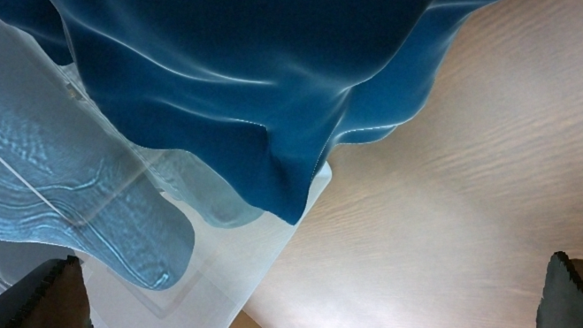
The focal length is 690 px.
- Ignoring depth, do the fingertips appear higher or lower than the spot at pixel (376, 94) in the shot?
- Lower.
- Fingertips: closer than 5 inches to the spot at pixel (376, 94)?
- Yep.
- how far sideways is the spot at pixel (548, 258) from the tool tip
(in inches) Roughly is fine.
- Right: 4 inches.
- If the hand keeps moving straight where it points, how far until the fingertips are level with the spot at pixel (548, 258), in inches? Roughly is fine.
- About 5 inches.
